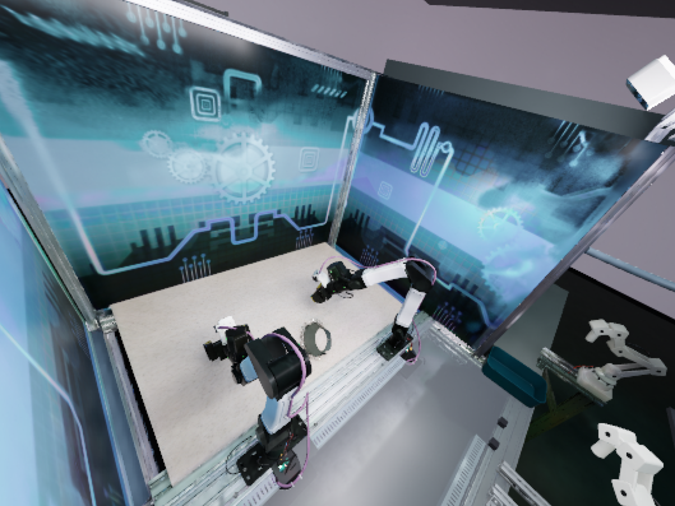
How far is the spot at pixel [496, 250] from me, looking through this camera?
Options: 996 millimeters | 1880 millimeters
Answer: 996 millimeters
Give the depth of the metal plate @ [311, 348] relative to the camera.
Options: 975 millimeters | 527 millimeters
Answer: 975 millimeters
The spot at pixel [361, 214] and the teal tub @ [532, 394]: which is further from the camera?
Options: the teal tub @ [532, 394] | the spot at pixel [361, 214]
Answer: the spot at pixel [361, 214]
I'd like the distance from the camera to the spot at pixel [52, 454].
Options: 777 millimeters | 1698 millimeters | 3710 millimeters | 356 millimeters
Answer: 356 millimeters
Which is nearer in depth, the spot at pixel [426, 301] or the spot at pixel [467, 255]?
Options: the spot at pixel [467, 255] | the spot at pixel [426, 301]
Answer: the spot at pixel [467, 255]
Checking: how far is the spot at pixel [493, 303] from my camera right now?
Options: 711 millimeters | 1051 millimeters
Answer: 1051 millimeters
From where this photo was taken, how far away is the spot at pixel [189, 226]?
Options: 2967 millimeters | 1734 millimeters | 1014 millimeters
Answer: 1014 millimeters
